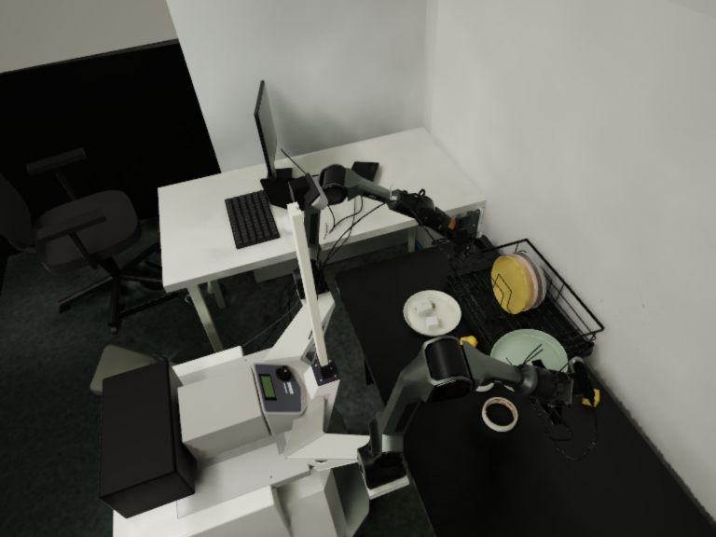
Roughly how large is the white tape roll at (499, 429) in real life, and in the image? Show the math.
Actual size ~ 9.3 cm
Opposite edges: (482, 414), (517, 414)
Size in pixels = 517 - 482 = 35 px
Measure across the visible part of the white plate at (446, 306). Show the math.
Actual size ~ 18.5 cm
Opposite edges: (403, 313), (461, 313)
Size in pixels = 461 - 403 = 58 px
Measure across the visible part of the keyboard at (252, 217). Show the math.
Actual size ~ 15.8 cm
Opposite edges: (230, 224), (272, 213)
Size in pixels = sqrt((272 - 230)**2 + (224 - 213)**2) = 43 px
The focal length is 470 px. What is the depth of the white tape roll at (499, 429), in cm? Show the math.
Depth = focal length * actual size / size in pixels = 470 * 9.3 / 35 = 124.9 cm
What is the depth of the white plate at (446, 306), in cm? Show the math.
Depth = focal length * actual size / size in pixels = 470 * 18.5 / 58 = 149.9 cm
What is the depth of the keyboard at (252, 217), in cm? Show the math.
Depth = focal length * actual size / size in pixels = 470 * 15.8 / 43 = 172.7 cm
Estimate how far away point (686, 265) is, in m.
1.01
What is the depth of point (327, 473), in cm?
131.9
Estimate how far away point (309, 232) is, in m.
1.30
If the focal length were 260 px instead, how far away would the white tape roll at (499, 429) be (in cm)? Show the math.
Depth = focal length * actual size / size in pixels = 260 * 9.3 / 35 = 69.1 cm
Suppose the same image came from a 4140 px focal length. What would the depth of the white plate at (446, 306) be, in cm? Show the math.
Depth = focal length * actual size / size in pixels = 4140 * 18.5 / 58 = 1320.5 cm
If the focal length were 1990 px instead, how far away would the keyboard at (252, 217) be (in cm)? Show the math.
Depth = focal length * actual size / size in pixels = 1990 * 15.8 / 43 = 731.2 cm
